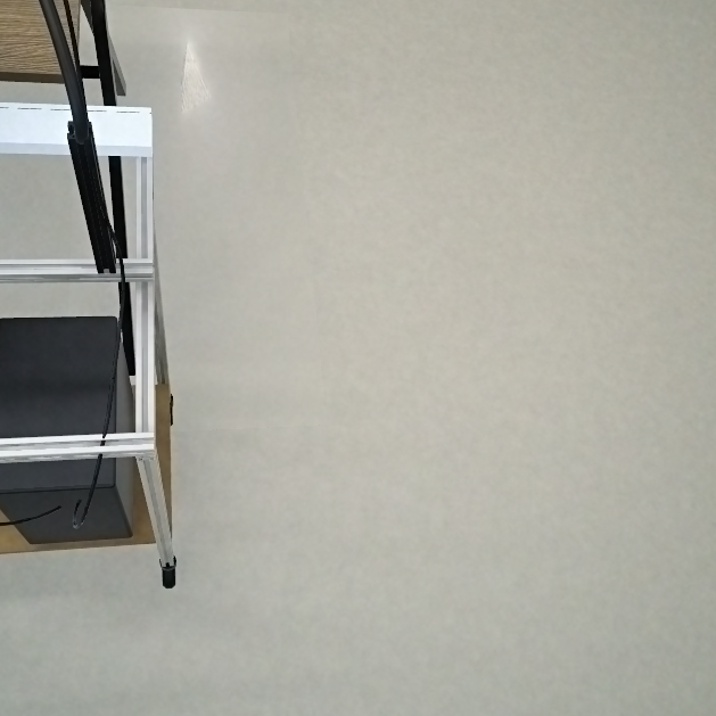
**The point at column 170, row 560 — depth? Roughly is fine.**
138 cm.

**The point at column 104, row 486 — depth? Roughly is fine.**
107 cm.

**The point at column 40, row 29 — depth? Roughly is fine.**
105 cm.

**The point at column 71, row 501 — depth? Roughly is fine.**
111 cm.

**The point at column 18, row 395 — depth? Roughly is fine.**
110 cm.

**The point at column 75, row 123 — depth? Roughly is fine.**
71 cm.

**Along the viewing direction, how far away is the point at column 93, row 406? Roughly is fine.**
111 cm.

